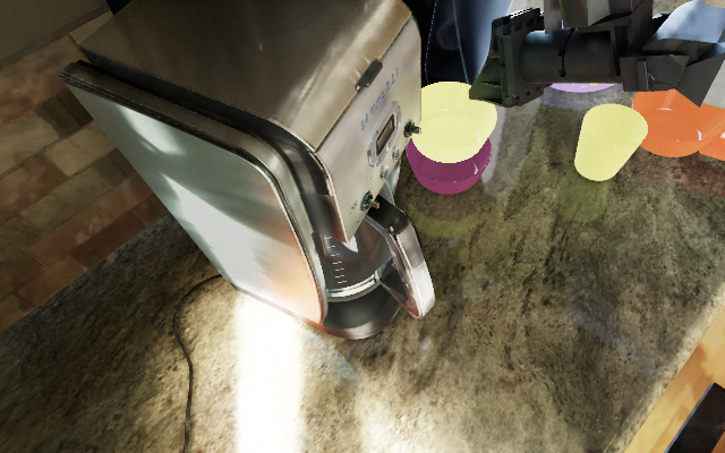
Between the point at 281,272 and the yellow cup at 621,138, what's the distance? 0.501 m
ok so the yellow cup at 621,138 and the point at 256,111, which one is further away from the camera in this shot The yellow cup at 621,138
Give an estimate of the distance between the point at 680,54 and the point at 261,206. 0.374 m
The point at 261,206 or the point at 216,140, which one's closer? The point at 216,140
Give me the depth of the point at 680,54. 0.390 m
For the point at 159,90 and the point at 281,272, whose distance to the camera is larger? The point at 281,272
